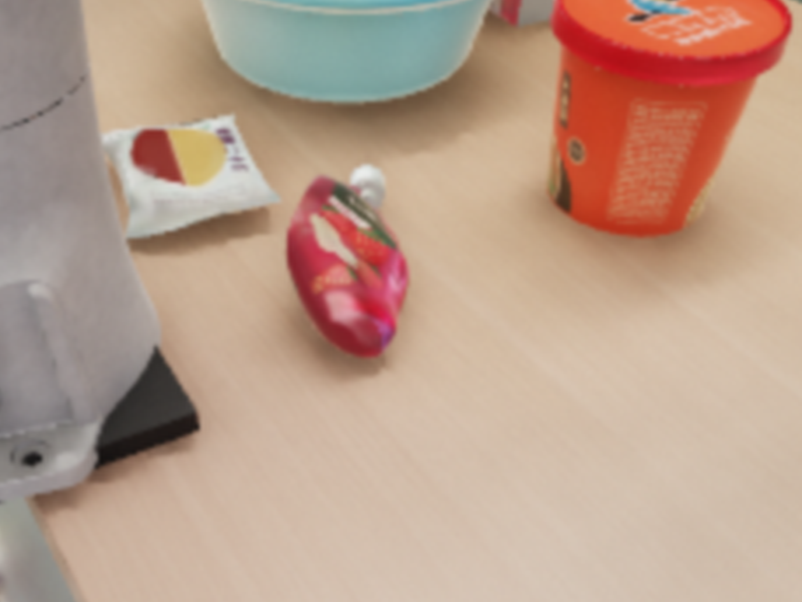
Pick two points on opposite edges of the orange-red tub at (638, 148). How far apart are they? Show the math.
Real span ≈ 8.7 cm
Edge pixels: (550, 134), (720, 161)
Span in the image = √((720 - 550)² + (161 - 134)²) = 172 px
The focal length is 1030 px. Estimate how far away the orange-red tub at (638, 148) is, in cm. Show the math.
Depth = focal length · real span / span in the image = 1030 · 8.7 / 172 = 52.1 cm
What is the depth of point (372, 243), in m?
0.50
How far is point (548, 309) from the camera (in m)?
0.51
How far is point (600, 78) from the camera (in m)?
0.50
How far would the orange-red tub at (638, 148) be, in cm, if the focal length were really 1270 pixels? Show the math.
Depth = focal length · real span / span in the image = 1270 · 8.7 / 172 = 64.2 cm
